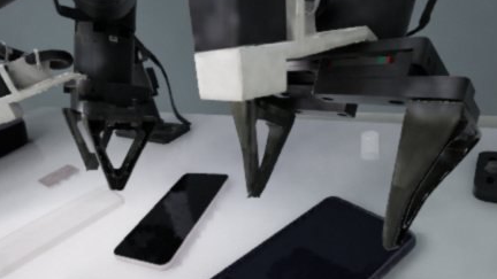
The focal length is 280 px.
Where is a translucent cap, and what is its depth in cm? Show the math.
Location: (366, 147)
Opposite edges: (369, 130), (369, 159)
Size in the image = 159 - 130 = 29 px
Actual size ~ 3.2 cm
Depth = focal length * actual size / size in the image = 280 * 3.2 / 29 = 30.9 cm
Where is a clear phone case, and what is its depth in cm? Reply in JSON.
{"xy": [2, 255], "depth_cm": 32.3}
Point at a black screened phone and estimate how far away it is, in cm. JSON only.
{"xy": [173, 212], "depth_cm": 30.4}
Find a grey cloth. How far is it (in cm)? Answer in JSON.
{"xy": [52, 180], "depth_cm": 48.6}
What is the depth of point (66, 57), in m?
0.268
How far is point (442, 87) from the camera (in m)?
0.114
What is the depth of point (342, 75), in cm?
14.6
